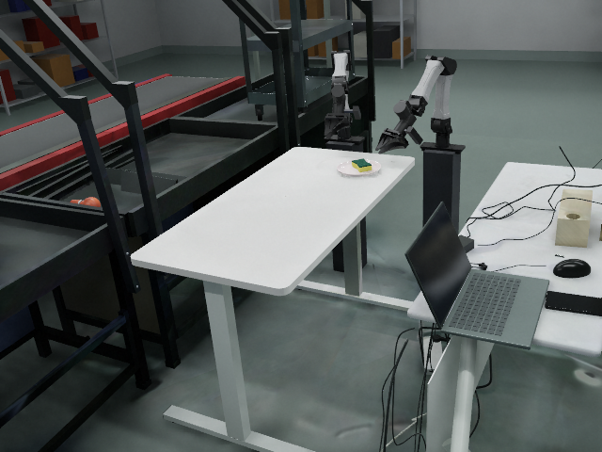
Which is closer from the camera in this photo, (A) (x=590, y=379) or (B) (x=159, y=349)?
(A) (x=590, y=379)

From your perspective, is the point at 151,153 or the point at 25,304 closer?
the point at 25,304

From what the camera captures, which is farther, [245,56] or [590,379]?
[245,56]

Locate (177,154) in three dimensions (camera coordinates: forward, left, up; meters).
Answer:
(3.387, 0.646, 0.371)

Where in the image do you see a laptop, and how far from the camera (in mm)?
(506, 298), 1708 mm

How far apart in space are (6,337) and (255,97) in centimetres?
184.7

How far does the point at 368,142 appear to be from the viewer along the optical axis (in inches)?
177.34

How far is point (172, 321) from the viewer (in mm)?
2797

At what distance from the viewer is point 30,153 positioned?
3.21m

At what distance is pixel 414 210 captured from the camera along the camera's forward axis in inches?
164.29

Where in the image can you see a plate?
(347, 170)

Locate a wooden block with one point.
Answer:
[573,223]

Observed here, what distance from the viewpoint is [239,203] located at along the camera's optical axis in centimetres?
251.4

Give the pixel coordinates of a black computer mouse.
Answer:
[568, 268]

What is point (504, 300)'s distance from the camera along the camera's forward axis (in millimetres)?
1699

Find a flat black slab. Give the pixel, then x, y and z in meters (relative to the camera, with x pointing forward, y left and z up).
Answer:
(584,302), at (1.665, -0.728, -0.197)

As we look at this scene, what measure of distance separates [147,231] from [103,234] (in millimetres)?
217

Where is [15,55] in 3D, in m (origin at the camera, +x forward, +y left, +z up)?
(2.216, 0.975, 0.583)

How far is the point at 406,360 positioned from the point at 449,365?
1120 millimetres

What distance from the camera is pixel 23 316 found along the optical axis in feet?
9.38

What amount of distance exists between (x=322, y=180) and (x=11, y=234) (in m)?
1.27

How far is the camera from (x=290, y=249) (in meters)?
2.13
